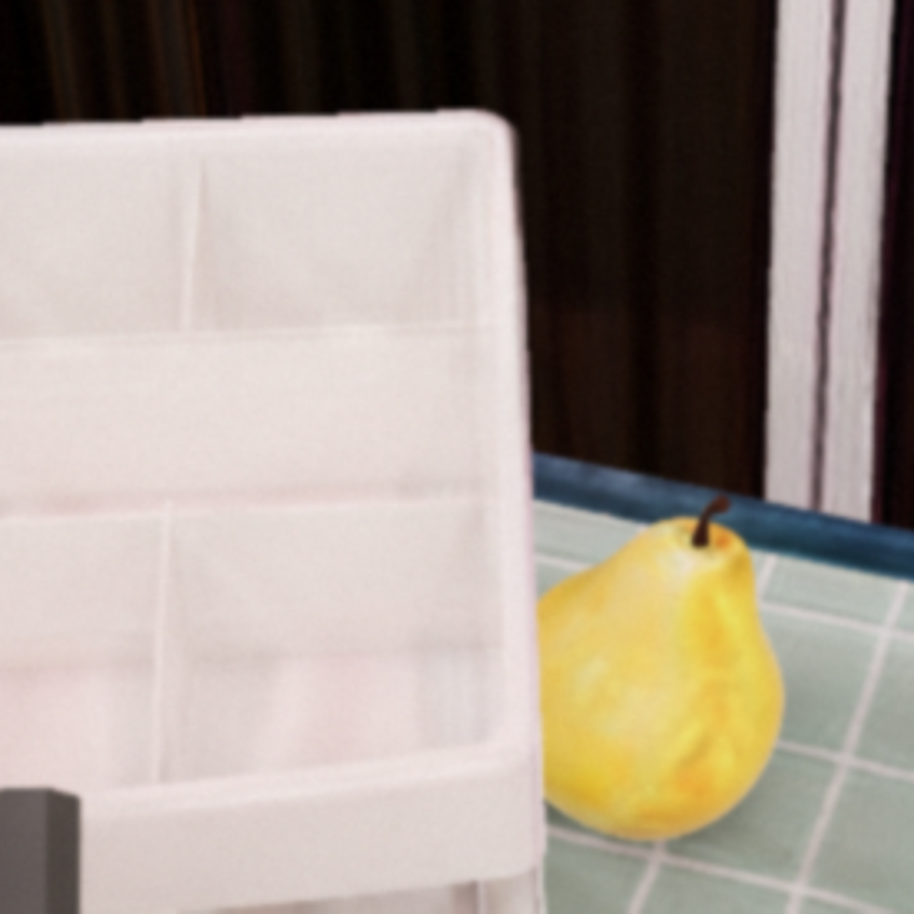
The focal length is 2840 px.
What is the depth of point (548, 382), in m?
1.062
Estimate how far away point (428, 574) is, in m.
0.527
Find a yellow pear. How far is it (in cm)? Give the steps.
Pixel: (617, 707)
Edge pixels: (614, 553), (688, 833)
Apparent span = √((688 − 614)² + (833 − 553)²) = 290 px
Physical span ≈ 7.6 cm
Depth = focal length × physical span / apparent span = 2840 × 7.6 / 290 = 74.4 cm
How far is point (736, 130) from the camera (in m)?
0.981
